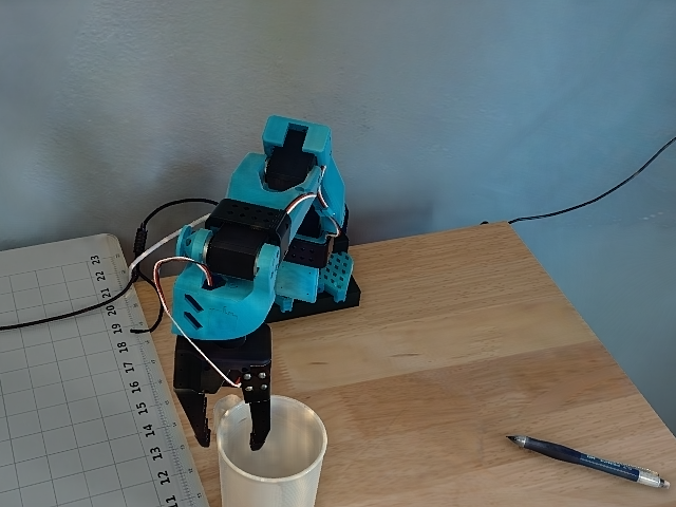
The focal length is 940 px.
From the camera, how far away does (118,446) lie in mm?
782

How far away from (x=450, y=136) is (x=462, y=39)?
0.122m

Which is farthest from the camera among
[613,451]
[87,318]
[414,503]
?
[87,318]

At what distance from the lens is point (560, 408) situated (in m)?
0.865

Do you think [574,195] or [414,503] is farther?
[574,195]

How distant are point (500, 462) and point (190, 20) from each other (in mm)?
495

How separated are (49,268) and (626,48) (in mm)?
681

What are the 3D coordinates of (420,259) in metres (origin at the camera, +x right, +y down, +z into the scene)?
(0.088, 0.006, 1.008)

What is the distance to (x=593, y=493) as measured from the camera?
795 mm

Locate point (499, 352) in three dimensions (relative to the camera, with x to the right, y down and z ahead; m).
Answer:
(0.155, 0.095, 0.912)

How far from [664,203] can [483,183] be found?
0.946ft

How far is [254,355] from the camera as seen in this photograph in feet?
2.056

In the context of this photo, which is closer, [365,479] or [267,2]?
[365,479]

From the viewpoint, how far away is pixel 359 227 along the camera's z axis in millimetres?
1124

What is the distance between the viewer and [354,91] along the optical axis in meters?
1.001

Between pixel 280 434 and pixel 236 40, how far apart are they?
40.0cm

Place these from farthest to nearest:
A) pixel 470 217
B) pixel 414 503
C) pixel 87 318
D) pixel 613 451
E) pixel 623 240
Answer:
pixel 623 240 > pixel 470 217 > pixel 87 318 > pixel 613 451 > pixel 414 503

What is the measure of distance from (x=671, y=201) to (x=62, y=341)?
81.9cm

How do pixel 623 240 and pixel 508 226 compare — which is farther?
pixel 623 240

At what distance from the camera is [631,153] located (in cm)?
118.8

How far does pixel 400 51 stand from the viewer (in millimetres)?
988

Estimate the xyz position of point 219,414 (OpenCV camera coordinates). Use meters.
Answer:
(-0.093, 0.126, 0.737)

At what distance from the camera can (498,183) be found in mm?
1149
